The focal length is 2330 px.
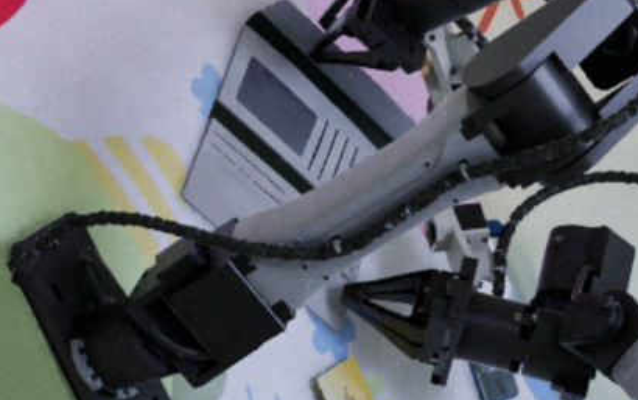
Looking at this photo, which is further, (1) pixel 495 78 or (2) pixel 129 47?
(2) pixel 129 47

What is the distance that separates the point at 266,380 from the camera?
1.821 metres

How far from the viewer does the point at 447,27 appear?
1876 mm

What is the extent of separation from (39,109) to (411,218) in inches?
12.60

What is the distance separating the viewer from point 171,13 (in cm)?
185.4

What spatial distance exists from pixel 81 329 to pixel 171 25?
0.308m

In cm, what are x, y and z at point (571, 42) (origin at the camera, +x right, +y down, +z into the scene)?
(16.4, -10.2, 151.0)

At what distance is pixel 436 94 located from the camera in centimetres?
190.1

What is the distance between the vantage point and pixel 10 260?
1.656 m

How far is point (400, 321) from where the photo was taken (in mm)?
1855

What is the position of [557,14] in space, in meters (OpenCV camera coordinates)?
(0.156, -0.121, 1.520)

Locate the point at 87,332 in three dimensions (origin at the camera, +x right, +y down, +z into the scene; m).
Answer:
(-0.163, 0.093, 1.649)

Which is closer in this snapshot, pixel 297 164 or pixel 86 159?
pixel 86 159

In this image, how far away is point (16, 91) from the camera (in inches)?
67.13

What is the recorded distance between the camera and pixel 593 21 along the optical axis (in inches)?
59.60

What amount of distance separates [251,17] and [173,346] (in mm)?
393

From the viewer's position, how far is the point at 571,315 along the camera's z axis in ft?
5.988

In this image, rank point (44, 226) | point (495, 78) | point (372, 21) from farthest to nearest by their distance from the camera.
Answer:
point (372, 21)
point (44, 226)
point (495, 78)

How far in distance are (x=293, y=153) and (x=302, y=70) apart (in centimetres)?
8.1

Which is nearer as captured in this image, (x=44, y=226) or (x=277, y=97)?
(x=44, y=226)

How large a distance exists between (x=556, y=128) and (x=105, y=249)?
387mm

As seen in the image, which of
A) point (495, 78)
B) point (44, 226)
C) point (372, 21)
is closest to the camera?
point (495, 78)

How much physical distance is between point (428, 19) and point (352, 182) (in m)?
0.287
